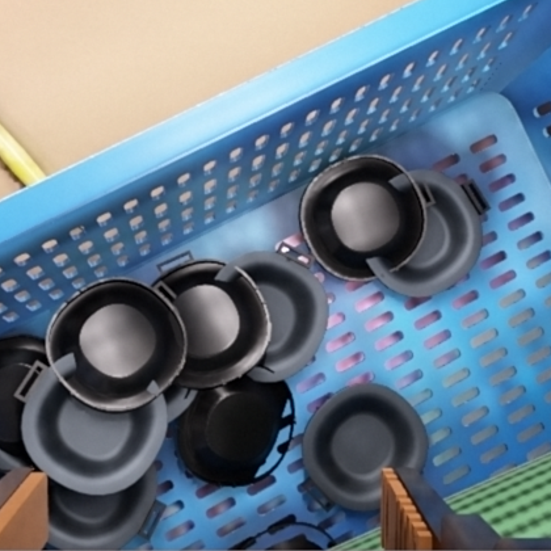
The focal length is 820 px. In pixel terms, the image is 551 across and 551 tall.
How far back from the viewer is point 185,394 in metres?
0.387

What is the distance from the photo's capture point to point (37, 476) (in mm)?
162

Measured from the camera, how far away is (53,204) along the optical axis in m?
0.283

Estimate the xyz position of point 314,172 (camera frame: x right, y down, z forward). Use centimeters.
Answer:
(1.9, -5.1, 41.0)

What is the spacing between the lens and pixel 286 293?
41.1 centimetres

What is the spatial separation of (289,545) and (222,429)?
71 millimetres

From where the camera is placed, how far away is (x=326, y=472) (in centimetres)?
40.6

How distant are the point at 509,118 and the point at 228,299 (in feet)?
0.582

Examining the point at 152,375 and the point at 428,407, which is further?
the point at 428,407

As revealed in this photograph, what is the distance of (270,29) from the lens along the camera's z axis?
419mm

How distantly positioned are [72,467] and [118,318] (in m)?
0.069

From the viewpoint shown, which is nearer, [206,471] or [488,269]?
[206,471]

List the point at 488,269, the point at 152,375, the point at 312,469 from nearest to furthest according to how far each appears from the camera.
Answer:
the point at 152,375 → the point at 312,469 → the point at 488,269

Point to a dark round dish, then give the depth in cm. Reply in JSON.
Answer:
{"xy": [116, 319], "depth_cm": 37.3}

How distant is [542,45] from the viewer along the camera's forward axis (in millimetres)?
390

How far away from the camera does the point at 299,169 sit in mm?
393

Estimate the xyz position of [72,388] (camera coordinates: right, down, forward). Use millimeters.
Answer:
(-91, 51, 364)

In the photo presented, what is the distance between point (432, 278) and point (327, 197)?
6.7 centimetres
